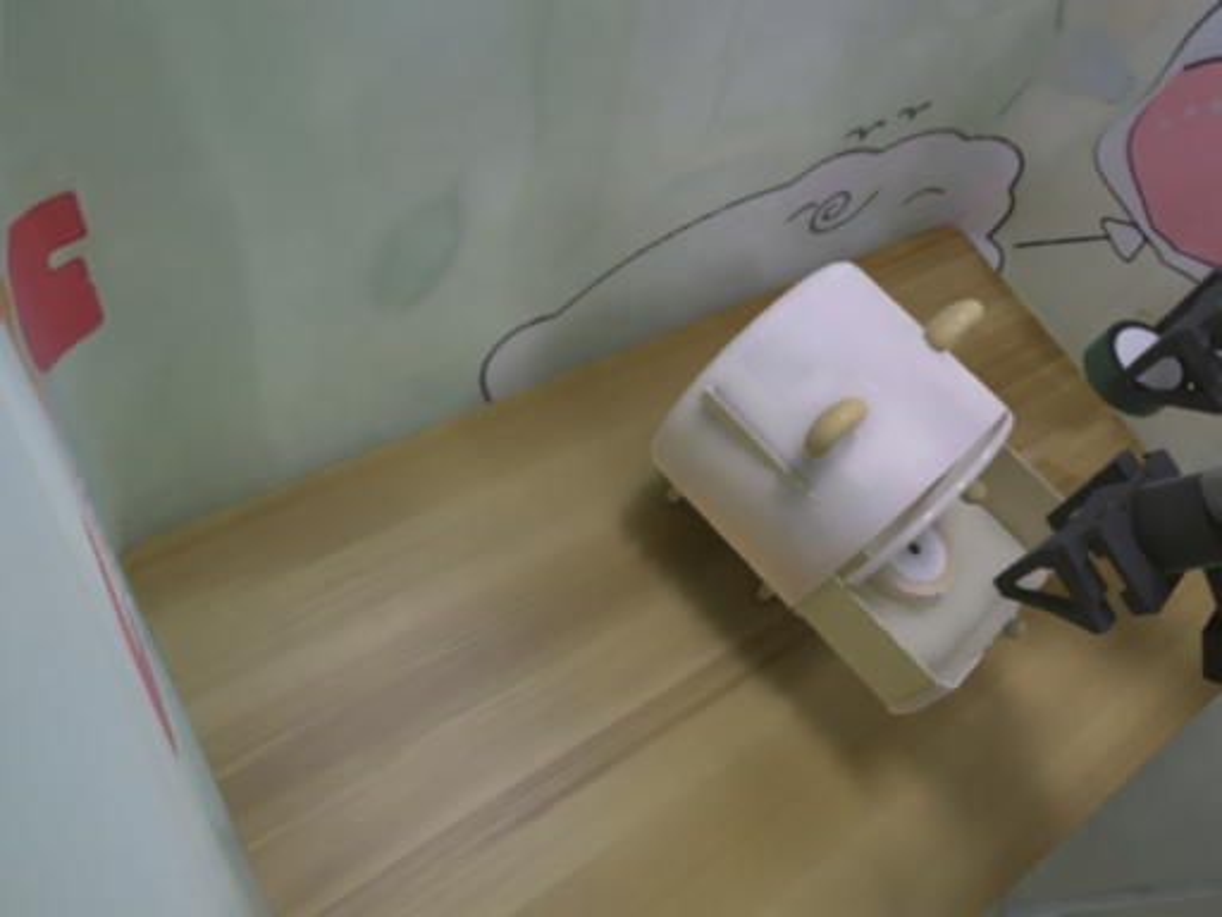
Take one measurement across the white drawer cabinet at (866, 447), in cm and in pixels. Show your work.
Real size ≈ 30.9 cm
Edges: (750, 322), (1019, 612)
Apparent size = √((1019 - 750)² + (612 - 322)²) = 396 px
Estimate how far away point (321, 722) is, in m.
0.680
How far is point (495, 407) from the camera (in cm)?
85.2
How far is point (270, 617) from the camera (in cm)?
70.6
